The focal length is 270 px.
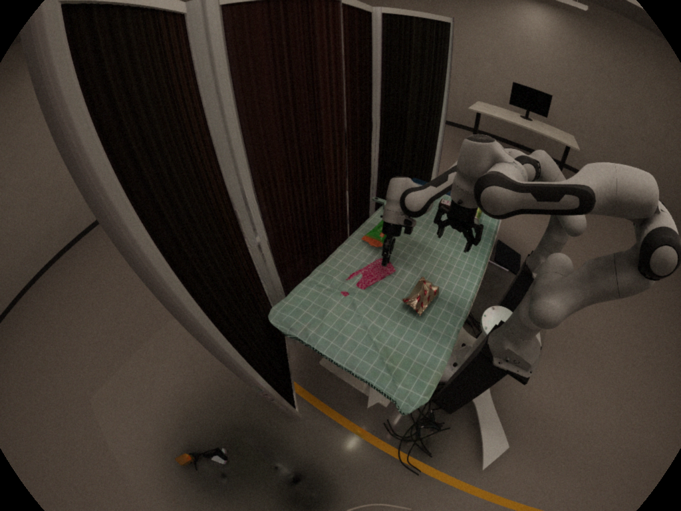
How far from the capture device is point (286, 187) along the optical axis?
0.976m

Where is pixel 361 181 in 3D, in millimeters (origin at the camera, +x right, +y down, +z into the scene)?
(123, -433, 1545)

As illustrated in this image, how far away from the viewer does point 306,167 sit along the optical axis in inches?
39.06

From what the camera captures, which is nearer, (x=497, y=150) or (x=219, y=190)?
(x=497, y=150)

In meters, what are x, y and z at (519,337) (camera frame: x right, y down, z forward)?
(0.543, 0.250, 0.669)

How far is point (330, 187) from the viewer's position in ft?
3.777

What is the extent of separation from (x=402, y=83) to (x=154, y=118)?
1412 mm

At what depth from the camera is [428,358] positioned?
0.815 metres

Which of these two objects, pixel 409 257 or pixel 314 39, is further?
pixel 409 257

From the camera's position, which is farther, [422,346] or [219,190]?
[422,346]

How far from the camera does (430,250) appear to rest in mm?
1162

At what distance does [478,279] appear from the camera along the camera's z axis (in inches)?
40.54

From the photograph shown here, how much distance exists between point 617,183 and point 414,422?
1.415 metres

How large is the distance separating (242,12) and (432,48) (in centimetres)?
123.4

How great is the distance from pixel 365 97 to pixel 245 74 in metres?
0.803

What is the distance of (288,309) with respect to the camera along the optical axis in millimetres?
984

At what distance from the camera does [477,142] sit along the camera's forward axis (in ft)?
1.641
